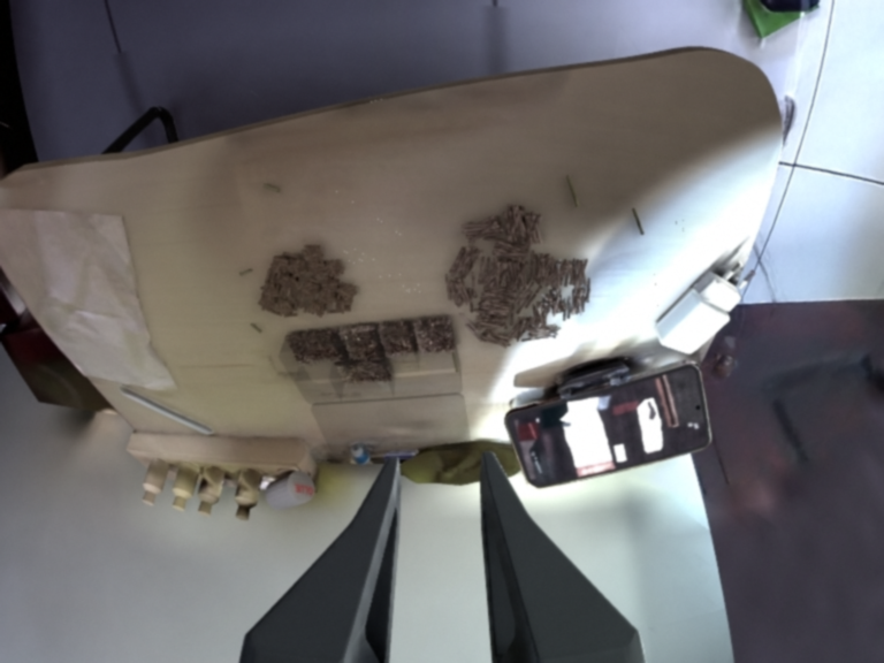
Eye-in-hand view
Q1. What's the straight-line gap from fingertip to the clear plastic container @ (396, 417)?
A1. The gap is 205 mm.

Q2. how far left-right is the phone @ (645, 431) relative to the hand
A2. That's 156 mm to the right.

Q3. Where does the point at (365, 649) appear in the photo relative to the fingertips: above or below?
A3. In the photo, the point at (365, 649) is below the fingertips.

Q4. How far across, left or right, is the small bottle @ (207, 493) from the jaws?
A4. 239 mm to the left, more or less.

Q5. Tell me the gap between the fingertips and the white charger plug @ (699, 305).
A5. 217 mm from the fingertips.

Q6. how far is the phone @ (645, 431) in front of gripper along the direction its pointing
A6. Around 123 mm forward.

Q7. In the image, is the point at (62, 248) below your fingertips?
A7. No.

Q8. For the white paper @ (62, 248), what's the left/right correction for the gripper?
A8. Best guess: 276 mm to the left.

